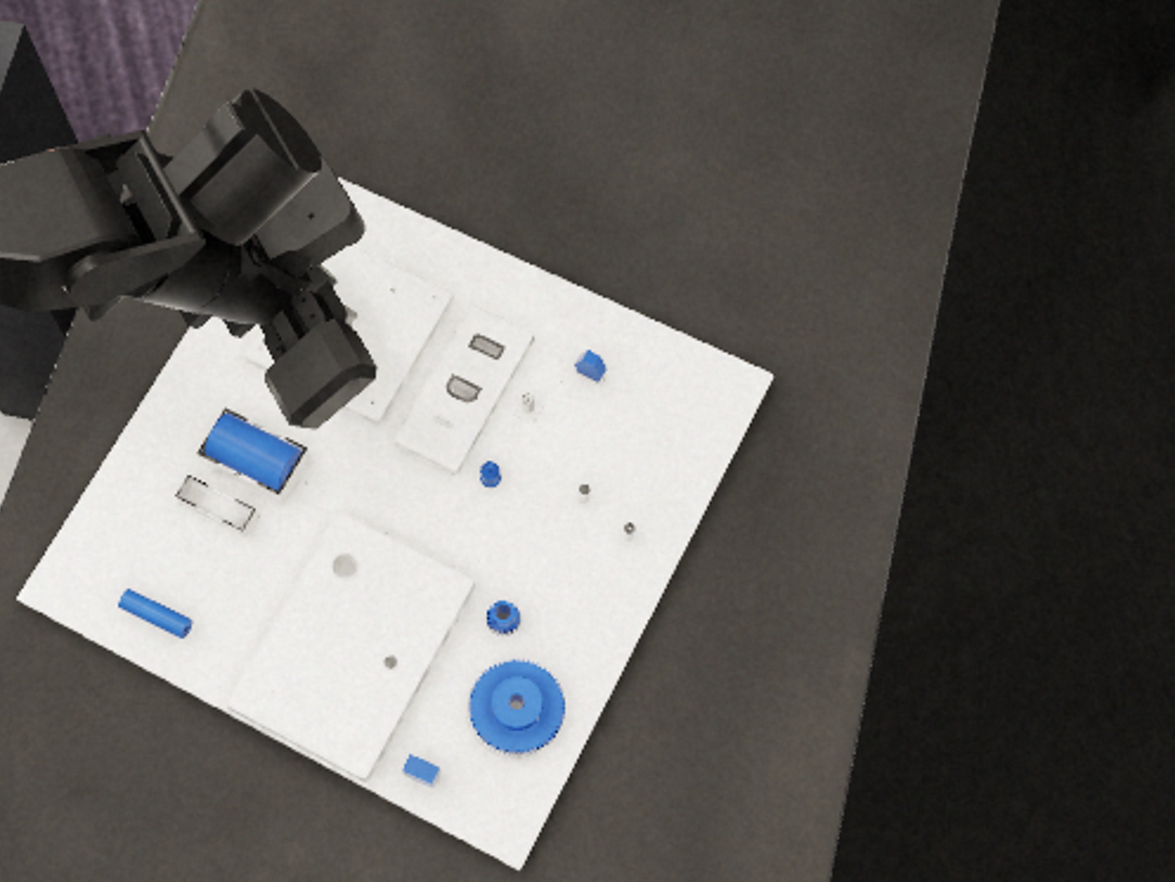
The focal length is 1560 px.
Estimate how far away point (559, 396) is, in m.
1.086
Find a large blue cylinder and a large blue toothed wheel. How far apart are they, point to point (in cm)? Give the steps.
Large blue cylinder: at (258, 459), depth ≈ 104.8 cm
Large blue toothed wheel: at (549, 696), depth ≈ 100.8 cm
Gap in the image plane ≈ 24.6 cm
Depth gap = 104.8 − 100.8 = 4.0 cm
Total distance = √(gap in the image plane² + depth gap²) = √(24.6² + 4.0²) = 24.9 cm
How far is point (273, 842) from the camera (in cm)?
100.5
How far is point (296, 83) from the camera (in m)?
1.190
